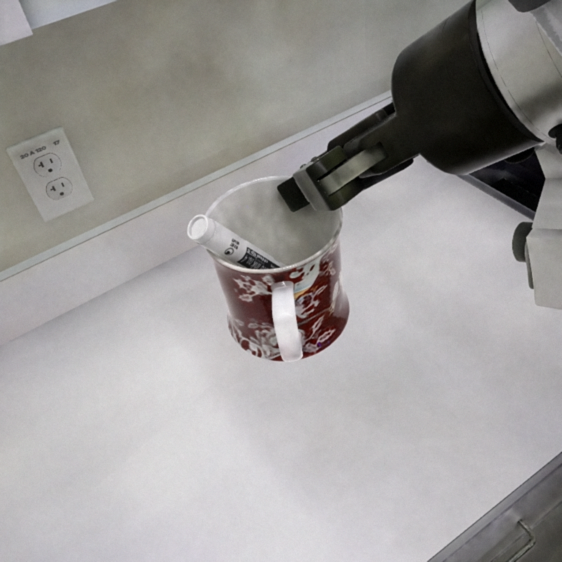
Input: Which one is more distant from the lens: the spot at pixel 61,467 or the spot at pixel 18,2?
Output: the spot at pixel 61,467
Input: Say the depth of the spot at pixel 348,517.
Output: 61 centimeters
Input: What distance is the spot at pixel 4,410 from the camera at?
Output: 76 centimeters
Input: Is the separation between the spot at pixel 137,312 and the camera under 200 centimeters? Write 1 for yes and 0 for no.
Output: 1
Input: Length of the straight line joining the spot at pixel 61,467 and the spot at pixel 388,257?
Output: 53 centimeters
